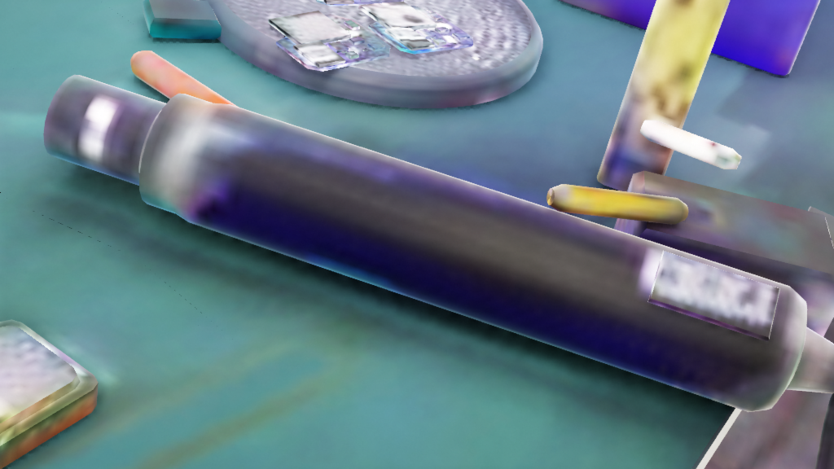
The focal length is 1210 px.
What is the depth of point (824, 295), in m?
0.302
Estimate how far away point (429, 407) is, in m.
0.271
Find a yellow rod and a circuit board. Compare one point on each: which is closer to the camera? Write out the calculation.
Yellow rod: pixel (630, 210), depth ≈ 29.6 cm
Circuit board: pixel (416, 28), depth ≈ 40.4 cm
Depths: 29.6 < 40.4
Closer to the camera: yellow rod
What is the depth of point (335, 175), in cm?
28.6
